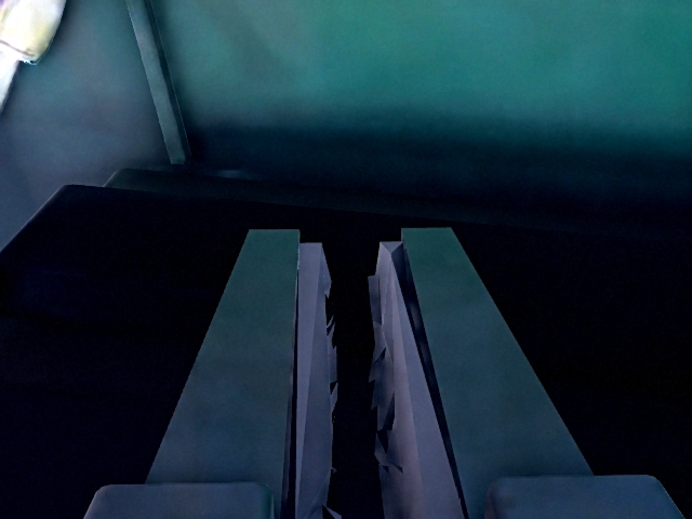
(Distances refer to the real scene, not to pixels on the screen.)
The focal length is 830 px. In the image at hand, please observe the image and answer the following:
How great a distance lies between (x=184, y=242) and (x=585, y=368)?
0.295 feet

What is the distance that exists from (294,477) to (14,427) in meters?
0.095

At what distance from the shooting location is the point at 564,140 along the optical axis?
0.749 feet

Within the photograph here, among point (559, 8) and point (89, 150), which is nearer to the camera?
point (559, 8)

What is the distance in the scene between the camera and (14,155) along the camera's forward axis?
254 mm

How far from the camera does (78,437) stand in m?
0.124

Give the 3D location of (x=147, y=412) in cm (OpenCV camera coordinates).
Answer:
(-3.1, 2.4, 12.9)

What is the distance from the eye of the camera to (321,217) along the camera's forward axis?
0.644 feet

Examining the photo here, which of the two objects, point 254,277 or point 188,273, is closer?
point 254,277

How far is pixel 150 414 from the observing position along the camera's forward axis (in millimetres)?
128

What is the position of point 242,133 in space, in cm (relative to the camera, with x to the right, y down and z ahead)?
(-3.0, -3.7, 24.0)

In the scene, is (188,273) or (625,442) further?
(188,273)

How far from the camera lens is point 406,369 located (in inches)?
2.05

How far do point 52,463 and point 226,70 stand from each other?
0.455ft

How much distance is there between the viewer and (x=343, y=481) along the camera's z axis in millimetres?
118

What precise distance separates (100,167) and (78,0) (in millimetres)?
50

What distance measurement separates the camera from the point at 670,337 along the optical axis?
0.161 m
